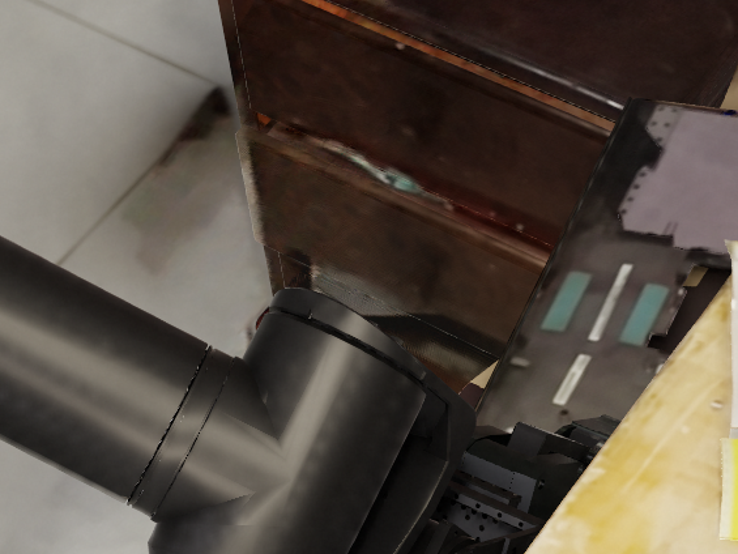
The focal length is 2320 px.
| the spot at pixel (x=124, y=480) depth (from camera) | 0.94 m |
| depth reading for the spot at pixel (x=439, y=152) | 1.83 m |
| nearer item, the spot at pixel (x=559, y=92) vs the spot at pixel (x=122, y=434) | The spot at pixel (x=122, y=434) |
| range to the spot at pixel (x=96, y=35) | 2.55 m |
